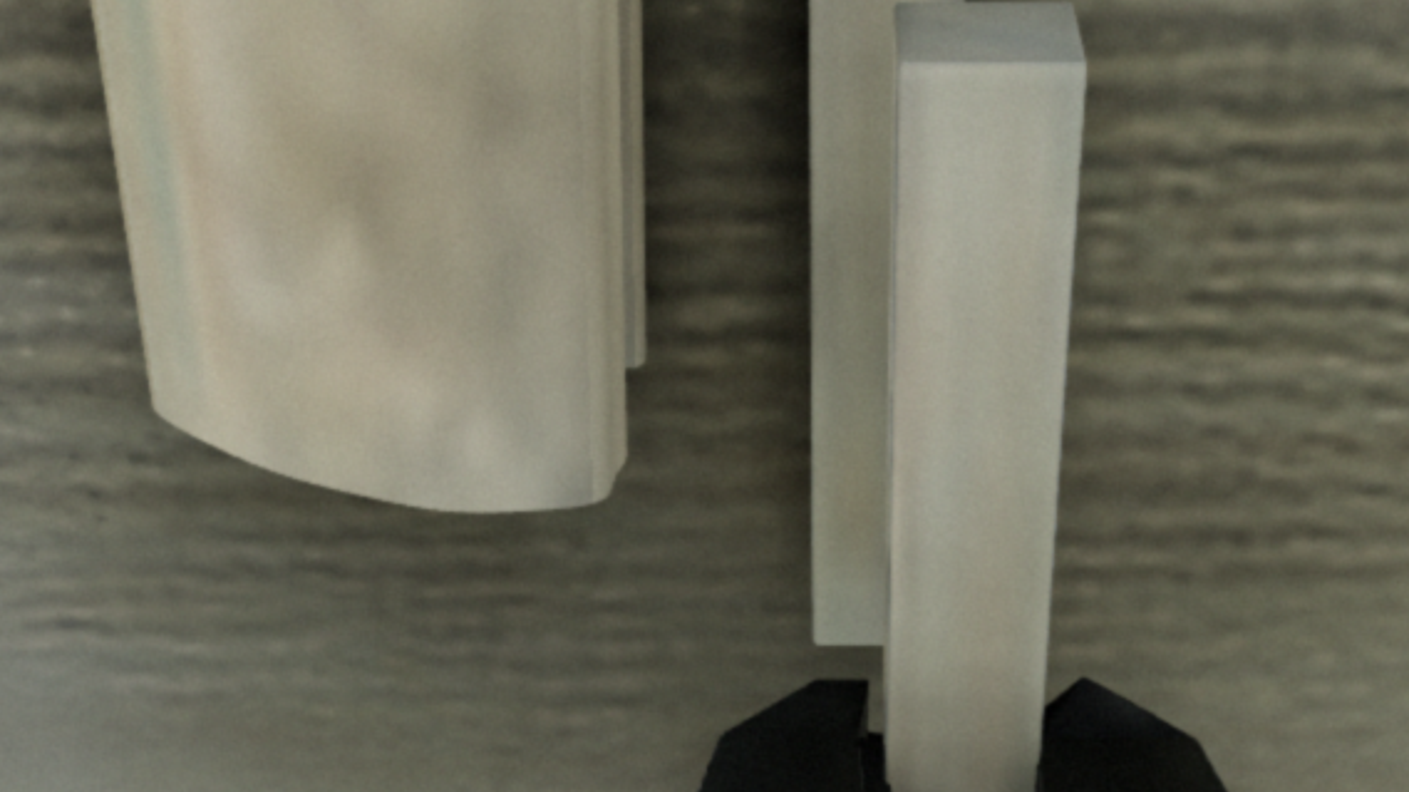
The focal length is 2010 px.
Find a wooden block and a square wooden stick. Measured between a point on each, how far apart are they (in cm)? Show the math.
Wooden block: pixel (437, 316), depth: about 12.5 cm
Square wooden stick: pixel (986, 187), depth: about 11.2 cm
Offset in the image plane: about 3.4 cm
Depth offset = 12.5 - 11.2 = 1.3 cm
Distance = sqrt(offset in the image plane^2 + depth offset^2) = sqrt(3.4^2 + 1.3^2) = 3.6 cm
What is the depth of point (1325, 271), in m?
0.155
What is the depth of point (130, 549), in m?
0.167
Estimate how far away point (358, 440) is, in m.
0.129
